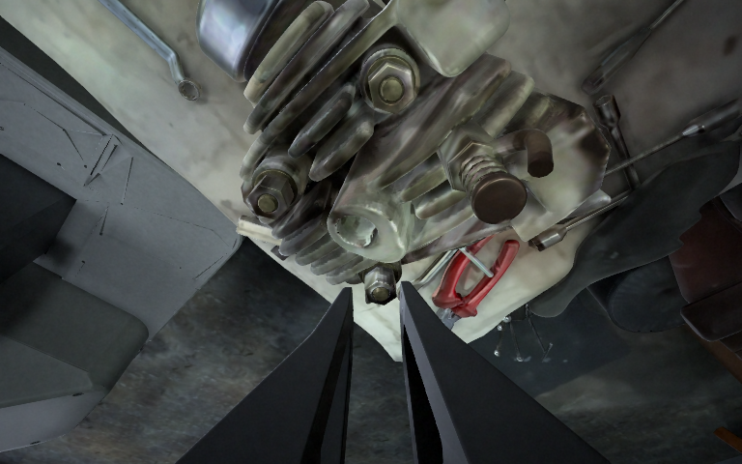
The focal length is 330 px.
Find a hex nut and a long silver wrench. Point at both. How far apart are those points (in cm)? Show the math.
Hex nut: pixel (382, 277), depth ≈ 11.7 cm
Long silver wrench: pixel (125, 12), depth ≈ 25.1 cm
Gap across the image ≈ 26.6 cm
Depth gap = 25.1 - 11.7 = 13.4 cm
Straight-line distance = √(gap across the image² + depth gap²) = √(26.6² + 13.4²) = 29.8 cm
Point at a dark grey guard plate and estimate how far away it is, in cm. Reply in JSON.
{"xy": [616, 237], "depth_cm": 33.8}
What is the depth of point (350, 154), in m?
0.090
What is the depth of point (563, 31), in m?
0.266
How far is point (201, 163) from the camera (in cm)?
32.7
